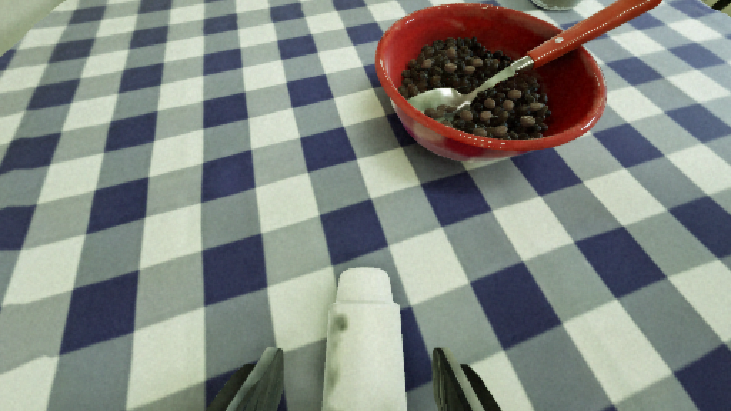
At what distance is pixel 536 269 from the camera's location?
0.150 metres

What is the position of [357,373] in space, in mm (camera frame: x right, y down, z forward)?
(-3, 73, 93)

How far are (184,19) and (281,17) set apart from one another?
13.0cm

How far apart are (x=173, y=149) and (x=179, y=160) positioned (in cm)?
1.6

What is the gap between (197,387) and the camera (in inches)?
4.88

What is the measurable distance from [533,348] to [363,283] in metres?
0.114

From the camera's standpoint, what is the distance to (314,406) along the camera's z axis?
120mm

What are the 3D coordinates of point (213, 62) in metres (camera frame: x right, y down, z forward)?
(-0.176, -0.166, 0.247)

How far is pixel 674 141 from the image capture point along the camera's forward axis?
0.195 meters

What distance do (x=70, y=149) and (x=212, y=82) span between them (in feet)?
0.452

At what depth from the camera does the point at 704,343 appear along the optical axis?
131 millimetres

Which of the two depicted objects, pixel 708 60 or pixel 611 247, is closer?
pixel 611 247

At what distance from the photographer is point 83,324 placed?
0.138 metres

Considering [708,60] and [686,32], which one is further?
[686,32]

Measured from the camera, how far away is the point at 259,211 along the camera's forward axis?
169mm

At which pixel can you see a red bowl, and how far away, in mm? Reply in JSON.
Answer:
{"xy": [561, 84], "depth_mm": 173}

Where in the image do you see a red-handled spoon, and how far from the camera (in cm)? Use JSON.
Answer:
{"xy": [580, 30], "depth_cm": 15.7}

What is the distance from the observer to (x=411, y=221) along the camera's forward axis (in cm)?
16.5

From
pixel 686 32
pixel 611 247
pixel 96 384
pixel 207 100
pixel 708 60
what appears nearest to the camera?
pixel 96 384
